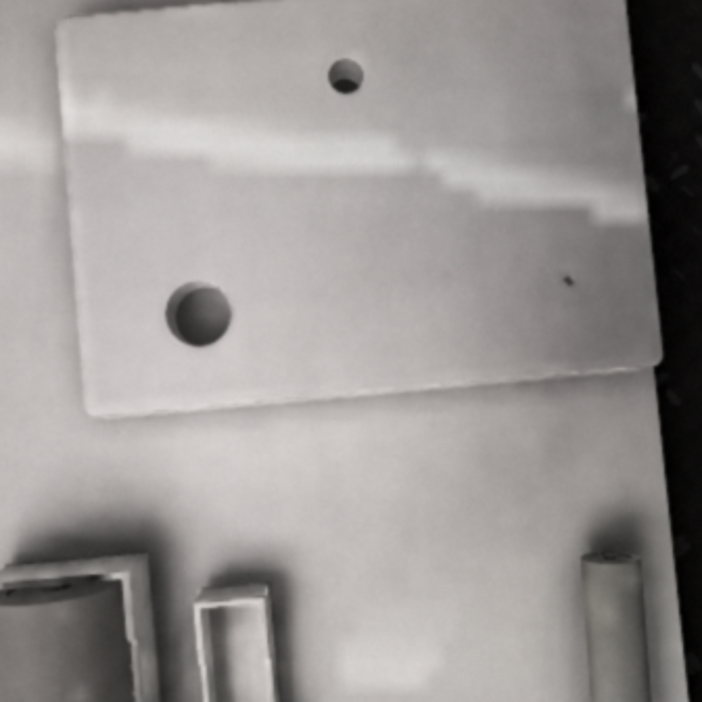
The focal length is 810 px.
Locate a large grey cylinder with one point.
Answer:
(30, 629)

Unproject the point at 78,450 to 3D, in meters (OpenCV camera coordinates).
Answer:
(-0.074, 0.027, 0.220)

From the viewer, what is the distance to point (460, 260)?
211 millimetres

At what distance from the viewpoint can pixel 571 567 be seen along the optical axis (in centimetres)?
22.2

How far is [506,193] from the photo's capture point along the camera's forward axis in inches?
8.36

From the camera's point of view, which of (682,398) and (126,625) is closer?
(126,625)

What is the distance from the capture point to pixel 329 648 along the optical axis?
0.219m

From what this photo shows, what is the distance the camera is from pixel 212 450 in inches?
8.69

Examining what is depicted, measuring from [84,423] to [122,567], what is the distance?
1.64 inches

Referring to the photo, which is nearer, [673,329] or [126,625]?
[126,625]

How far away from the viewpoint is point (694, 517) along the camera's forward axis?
23.1 cm

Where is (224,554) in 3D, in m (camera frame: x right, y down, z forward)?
(-0.034, 0.055, 0.220)

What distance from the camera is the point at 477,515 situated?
0.729 feet

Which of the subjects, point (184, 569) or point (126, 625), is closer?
point (126, 625)

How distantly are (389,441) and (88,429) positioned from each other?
8.2 cm

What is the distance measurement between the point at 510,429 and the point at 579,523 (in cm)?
3.2

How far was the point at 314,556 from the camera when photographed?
220 millimetres
